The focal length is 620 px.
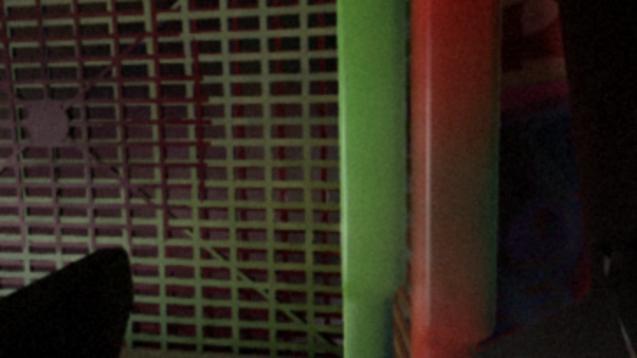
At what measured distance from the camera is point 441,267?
12.5 cm

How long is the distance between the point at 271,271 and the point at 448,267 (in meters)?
0.124

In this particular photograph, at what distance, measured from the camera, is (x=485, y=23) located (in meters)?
0.118

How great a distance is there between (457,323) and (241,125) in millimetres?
135

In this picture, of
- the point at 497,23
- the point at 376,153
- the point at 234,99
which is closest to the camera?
the point at 497,23

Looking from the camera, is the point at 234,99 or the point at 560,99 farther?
the point at 560,99

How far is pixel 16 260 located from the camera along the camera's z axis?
26.8 cm

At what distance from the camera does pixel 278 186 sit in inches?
9.24

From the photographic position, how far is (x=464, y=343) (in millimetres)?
129

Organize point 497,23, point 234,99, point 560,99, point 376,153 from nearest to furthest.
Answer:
point 497,23
point 376,153
point 234,99
point 560,99

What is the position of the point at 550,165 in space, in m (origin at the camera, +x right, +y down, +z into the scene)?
(0.157, -0.009, 0.410)

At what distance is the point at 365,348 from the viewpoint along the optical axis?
0.152 metres

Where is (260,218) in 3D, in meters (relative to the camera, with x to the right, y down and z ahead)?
(-0.042, 0.030, 0.463)

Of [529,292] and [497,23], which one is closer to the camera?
[497,23]

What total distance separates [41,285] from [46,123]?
0.184 metres

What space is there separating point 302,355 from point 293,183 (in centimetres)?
6.8

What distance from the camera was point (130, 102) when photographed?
0.247m

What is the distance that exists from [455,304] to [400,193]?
0.097ft

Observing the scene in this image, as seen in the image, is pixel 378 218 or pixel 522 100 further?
pixel 522 100

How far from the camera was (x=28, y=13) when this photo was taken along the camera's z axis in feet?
1.393

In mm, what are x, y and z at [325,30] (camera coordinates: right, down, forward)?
(3, -53, 223)

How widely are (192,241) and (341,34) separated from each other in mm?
133

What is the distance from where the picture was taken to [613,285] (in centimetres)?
10.8
